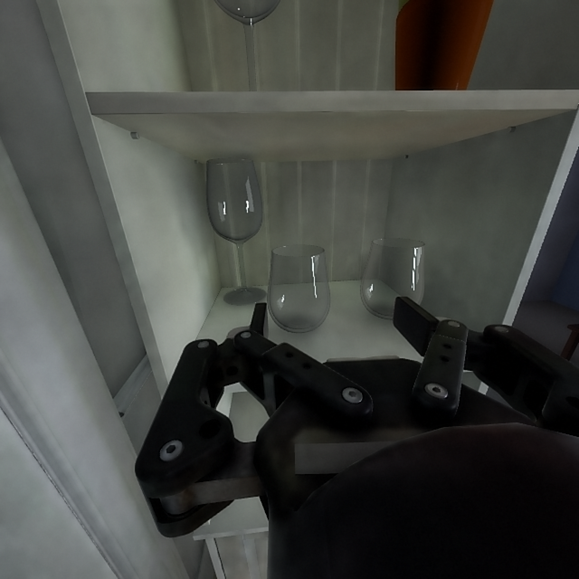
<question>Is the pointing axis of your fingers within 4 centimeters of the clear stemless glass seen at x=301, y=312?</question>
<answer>no</answer>
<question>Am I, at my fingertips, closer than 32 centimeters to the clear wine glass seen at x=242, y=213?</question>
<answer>yes</answer>
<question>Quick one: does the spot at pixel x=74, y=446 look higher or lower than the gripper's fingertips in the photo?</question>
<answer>The spot at pixel x=74, y=446 is lower in the photo.</answer>
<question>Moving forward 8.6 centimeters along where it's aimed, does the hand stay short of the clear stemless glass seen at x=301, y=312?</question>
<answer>yes</answer>
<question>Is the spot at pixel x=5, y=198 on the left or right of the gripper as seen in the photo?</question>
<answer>Left, I think.</answer>
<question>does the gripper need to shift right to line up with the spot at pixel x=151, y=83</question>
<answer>no</answer>
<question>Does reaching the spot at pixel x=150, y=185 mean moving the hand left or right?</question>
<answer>Left, judging by the image.</answer>
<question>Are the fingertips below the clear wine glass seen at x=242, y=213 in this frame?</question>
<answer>Yes.</answer>
